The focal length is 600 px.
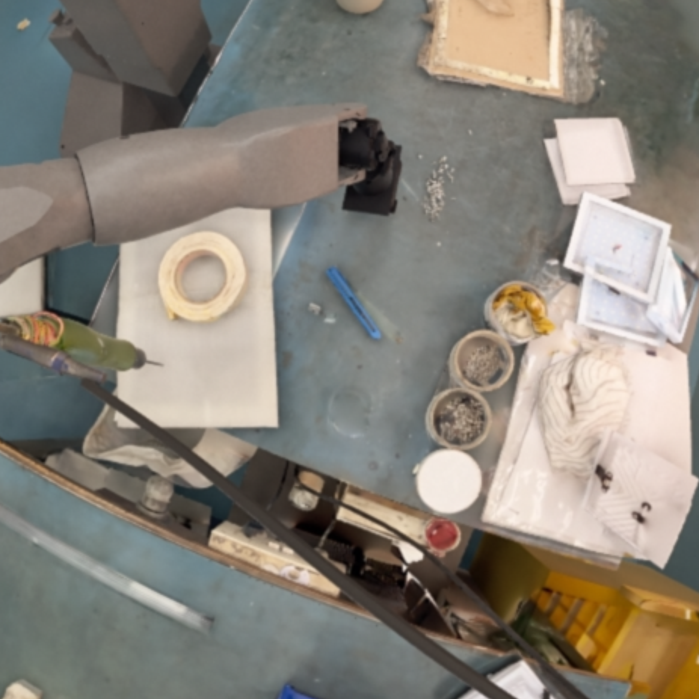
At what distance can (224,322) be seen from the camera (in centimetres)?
87.2

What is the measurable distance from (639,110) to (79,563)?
1.20 meters

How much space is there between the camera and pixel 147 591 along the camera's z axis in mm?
846

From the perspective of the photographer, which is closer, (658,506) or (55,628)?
(658,506)

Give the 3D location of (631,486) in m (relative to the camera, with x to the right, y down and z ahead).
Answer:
(0.397, 0.201, 0.775)

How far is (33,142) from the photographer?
1.76 m

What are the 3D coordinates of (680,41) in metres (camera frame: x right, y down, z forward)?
(0.632, -0.583, 0.920)

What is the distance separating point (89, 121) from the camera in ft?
4.30

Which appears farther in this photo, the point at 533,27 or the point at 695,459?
the point at 695,459

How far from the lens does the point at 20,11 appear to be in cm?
182.9

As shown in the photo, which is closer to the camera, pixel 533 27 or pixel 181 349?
pixel 181 349

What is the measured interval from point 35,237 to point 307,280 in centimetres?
46.9

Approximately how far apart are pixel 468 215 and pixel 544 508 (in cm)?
45.9

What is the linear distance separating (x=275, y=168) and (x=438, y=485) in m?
0.47

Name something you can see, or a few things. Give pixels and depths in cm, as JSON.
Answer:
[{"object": "rectangular board", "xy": [501, 44], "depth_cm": 92.1}, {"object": "beige masking tape roll", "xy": [200, 245], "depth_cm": 85.8}]

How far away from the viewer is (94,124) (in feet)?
4.30

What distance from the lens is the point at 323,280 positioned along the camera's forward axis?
2.928 ft

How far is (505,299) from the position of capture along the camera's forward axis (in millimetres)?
829
